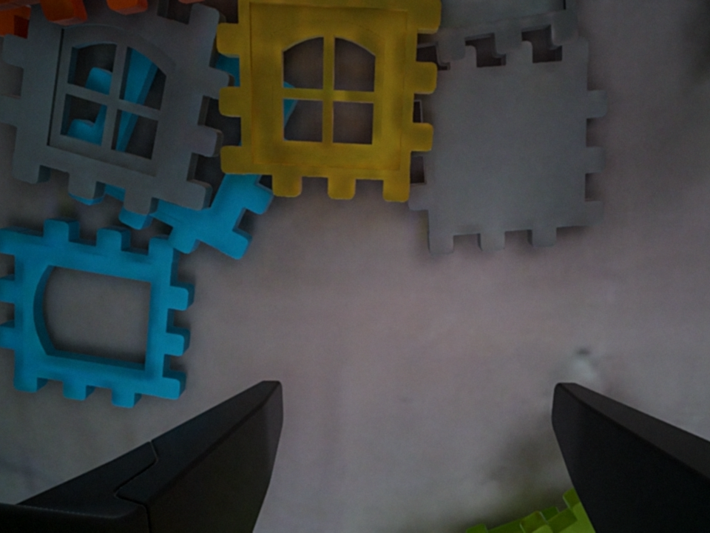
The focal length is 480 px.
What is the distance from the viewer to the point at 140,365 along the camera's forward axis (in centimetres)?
15.2

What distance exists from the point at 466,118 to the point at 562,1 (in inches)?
1.45

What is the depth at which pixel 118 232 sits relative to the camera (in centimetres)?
13.9

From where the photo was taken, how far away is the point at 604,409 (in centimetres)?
8.6

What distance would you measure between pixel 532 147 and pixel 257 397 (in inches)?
3.65

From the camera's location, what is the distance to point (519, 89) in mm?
123

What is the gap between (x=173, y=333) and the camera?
0.478 ft

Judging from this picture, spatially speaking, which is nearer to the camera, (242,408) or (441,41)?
(242,408)

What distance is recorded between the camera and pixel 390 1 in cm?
11.5

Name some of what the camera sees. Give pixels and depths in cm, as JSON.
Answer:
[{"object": "blue frame tile", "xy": [34, 257], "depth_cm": 14.2}, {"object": "grey tile", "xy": [194, 86], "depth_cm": 12.3}, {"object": "yellow window tile", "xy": [391, 133], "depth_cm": 12.4}]

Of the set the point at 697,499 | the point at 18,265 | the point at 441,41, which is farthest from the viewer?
the point at 18,265

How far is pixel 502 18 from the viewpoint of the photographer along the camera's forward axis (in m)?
0.121

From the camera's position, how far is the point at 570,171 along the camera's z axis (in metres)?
0.127

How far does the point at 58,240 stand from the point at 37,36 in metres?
0.052

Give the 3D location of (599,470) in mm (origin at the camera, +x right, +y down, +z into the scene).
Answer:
(44, 37, 84)

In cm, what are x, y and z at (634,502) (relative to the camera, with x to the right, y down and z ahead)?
(4.5, 3.8, 7.4)

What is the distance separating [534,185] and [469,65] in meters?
0.036

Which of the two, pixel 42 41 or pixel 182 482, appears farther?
pixel 42 41
